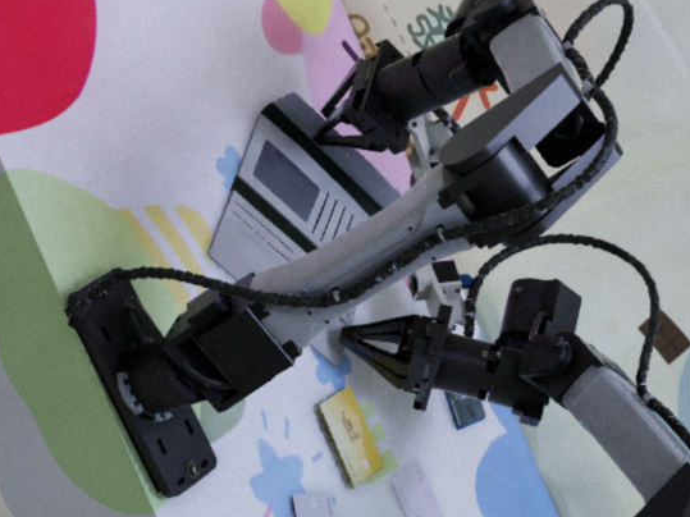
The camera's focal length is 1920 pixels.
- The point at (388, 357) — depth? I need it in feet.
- 6.1 feet
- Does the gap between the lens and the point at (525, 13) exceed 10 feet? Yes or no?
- no
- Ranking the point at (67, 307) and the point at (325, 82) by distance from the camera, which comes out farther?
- the point at (325, 82)
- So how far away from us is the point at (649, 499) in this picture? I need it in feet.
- 5.4 feet
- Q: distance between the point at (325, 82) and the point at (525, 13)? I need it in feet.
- 1.2 feet
